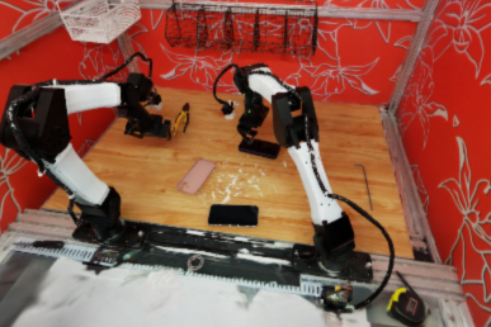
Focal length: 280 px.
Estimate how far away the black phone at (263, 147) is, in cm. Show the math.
True span: about 14.5 cm
Edges: (241, 142), (279, 151)
Span in pixels = sqrt((279 - 241)^2 + (151 - 142)^2) = 39 px
Distance = focal length * true span / span in pixels = 280 * 14.5 / 39 = 104.1 cm
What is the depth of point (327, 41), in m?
1.145
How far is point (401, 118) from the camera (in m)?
1.208
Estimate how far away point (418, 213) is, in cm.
90.8
